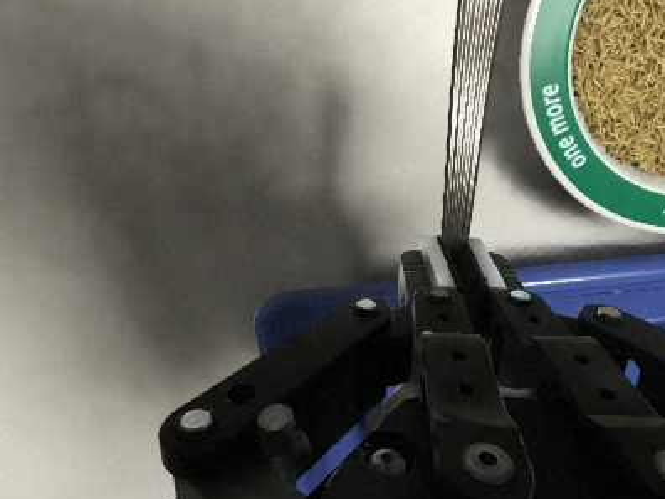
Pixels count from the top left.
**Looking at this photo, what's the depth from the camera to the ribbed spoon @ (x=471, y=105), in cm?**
approx. 14.4 cm

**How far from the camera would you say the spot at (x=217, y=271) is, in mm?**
approx. 302 mm

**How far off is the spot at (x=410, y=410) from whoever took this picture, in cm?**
approx. 8.7 cm

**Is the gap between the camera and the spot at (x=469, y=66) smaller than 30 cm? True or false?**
true

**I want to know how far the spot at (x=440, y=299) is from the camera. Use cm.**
approx. 12.2 cm

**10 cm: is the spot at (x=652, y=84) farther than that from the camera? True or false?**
true

